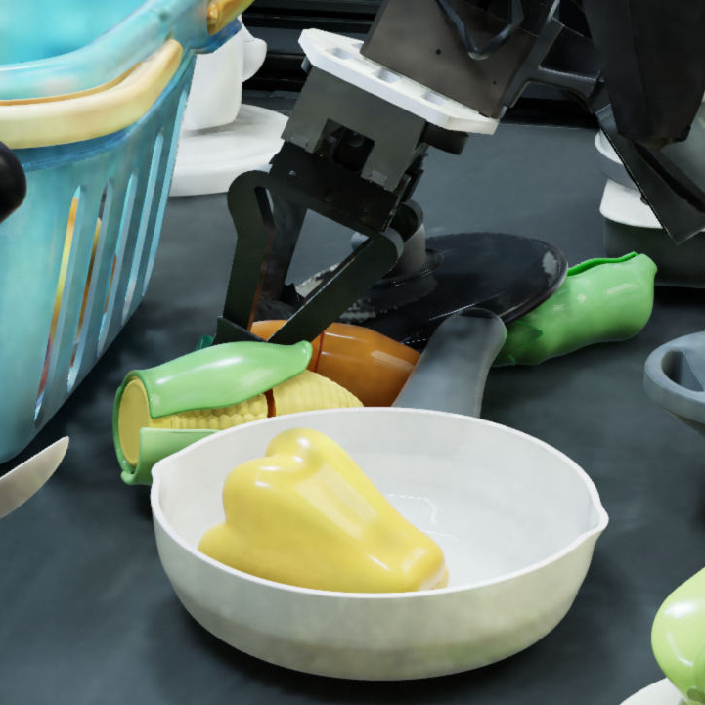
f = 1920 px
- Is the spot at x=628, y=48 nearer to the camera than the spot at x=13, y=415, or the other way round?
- the spot at x=628, y=48
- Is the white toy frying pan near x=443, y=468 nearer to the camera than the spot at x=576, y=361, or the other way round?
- the white toy frying pan near x=443, y=468
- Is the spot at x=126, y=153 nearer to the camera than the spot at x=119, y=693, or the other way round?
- the spot at x=119, y=693
